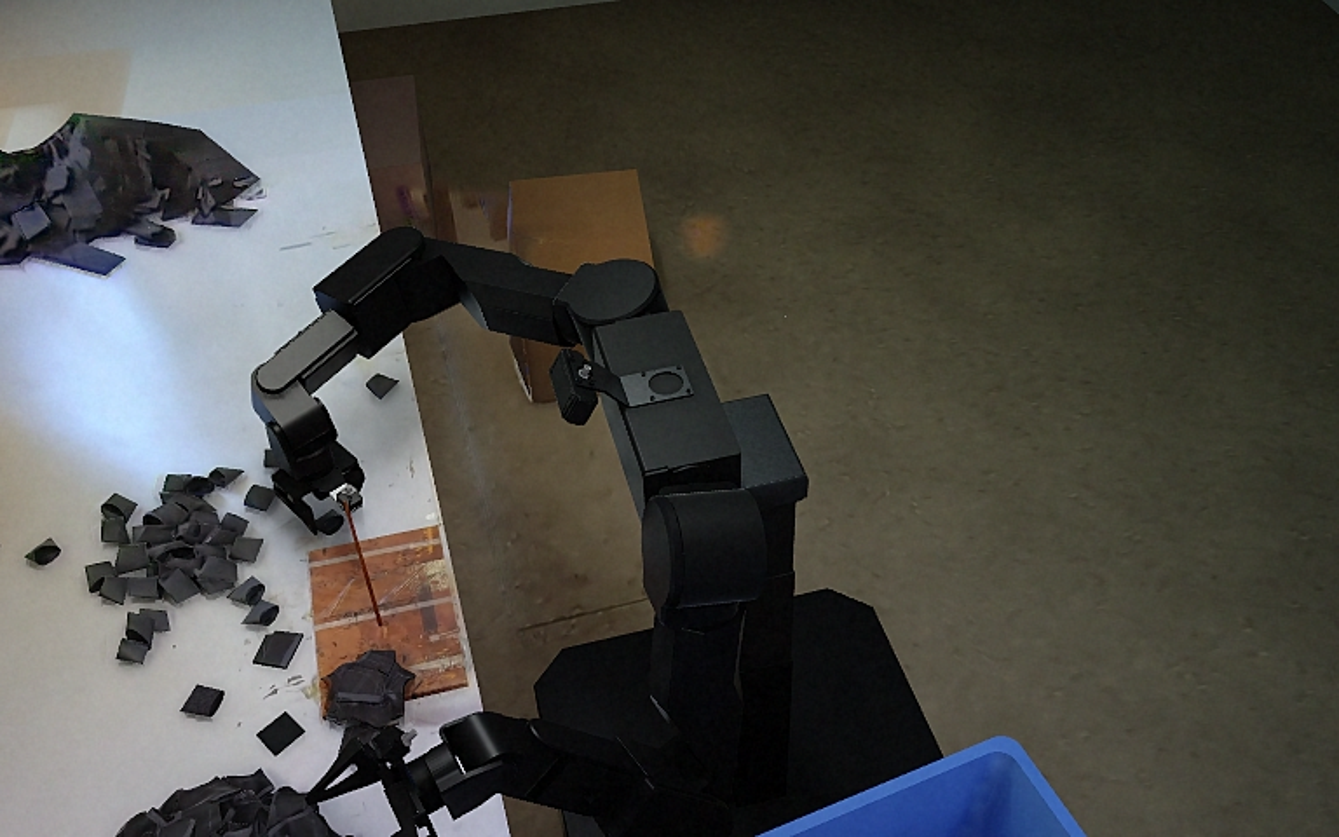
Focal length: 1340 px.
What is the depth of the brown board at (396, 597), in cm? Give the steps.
True size ≈ 17.8 cm
Opposite edges: (313, 614), (449, 588)
Apparent size = √((449 - 313)² + (614 - 588)²) = 138 px
Depth = focal length · true size / apparent size = 1340 · 17.8 / 138 = 172.8 cm
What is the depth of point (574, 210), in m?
3.141
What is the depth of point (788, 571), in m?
1.711
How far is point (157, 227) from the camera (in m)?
2.404
